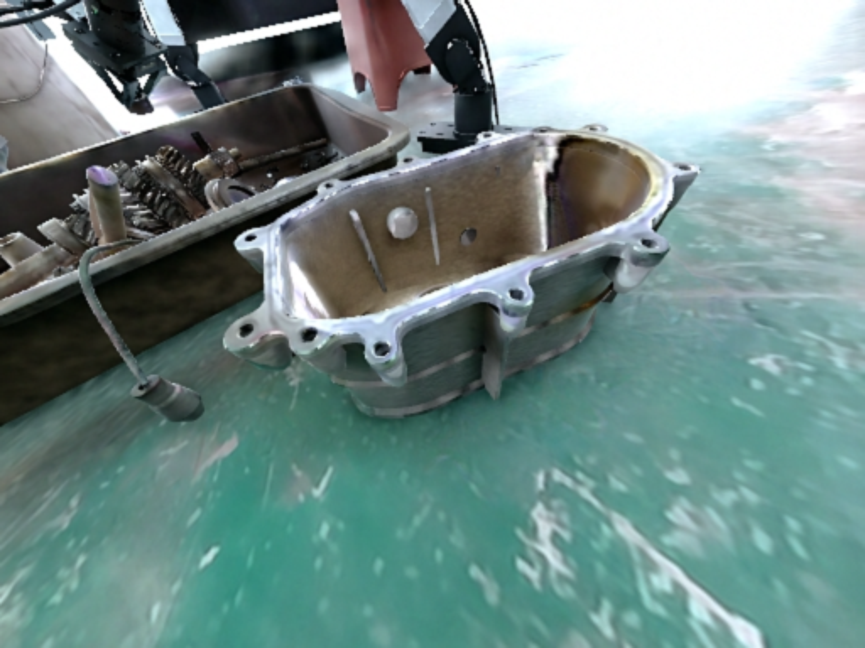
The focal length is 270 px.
Q: How wide must the gripper open to fit around the metal gearbox case at (446, 238) (mm)?
A: 232
Q: In this picture, how far from the camera is the dark grey cylinder at (169, 404) (mm)?
A: 196
Q: Please report the distance between the lens and the metal gearbox case at (446, 238). Use mm.
A: 260
Q: Between the metal gearbox case at (446, 238) and the dark grey cylinder at (169, 404), how far is it (mm)?
A: 255
